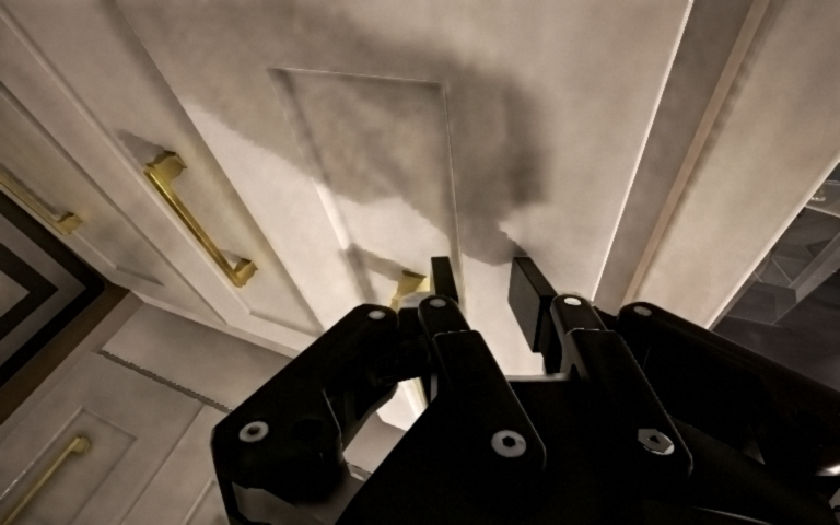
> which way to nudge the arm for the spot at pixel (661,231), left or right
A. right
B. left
A
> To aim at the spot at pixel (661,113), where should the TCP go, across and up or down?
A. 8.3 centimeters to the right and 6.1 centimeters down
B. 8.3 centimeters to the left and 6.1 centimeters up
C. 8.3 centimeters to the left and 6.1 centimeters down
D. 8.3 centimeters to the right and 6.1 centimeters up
D
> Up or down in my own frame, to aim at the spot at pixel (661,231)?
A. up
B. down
A
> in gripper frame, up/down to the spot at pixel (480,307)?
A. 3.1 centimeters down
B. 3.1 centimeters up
A
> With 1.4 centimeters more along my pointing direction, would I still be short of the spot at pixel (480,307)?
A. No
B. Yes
B
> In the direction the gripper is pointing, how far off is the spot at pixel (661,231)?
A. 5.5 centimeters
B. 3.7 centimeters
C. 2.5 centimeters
C
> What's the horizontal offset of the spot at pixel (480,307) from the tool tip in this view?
0.9 centimeters to the right
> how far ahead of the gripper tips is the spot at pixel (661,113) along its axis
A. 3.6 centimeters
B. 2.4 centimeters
A
